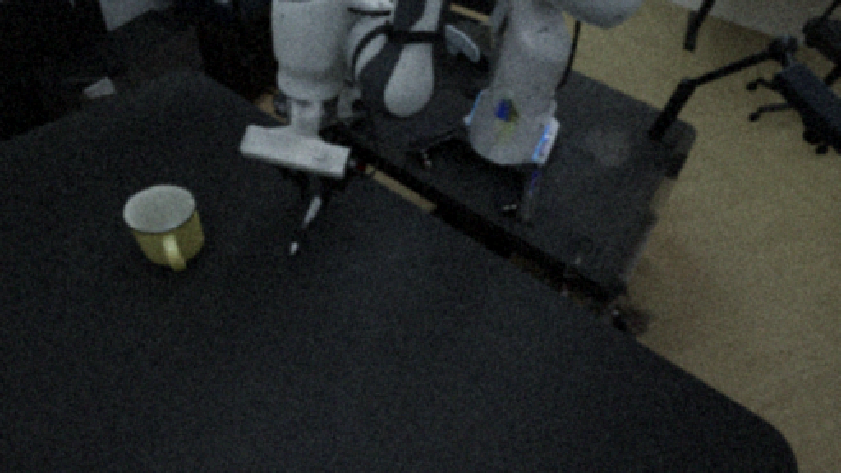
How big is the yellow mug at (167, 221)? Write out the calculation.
Actual span ≈ 12.1 cm
Edges: (144, 187), (191, 257)
Apparent span = √((191 - 144)² + (257 - 187)²) = 84 px
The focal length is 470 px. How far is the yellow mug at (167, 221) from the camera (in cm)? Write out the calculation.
Depth = focal length × actual span / apparent span = 470 × 12.1 / 84 = 67.7 cm
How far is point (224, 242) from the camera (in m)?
0.753
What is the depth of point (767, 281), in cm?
189.6
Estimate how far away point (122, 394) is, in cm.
58.6
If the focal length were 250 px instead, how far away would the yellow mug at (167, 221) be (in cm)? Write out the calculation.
Depth = focal length × actual span / apparent span = 250 × 12.1 / 84 = 36.0 cm
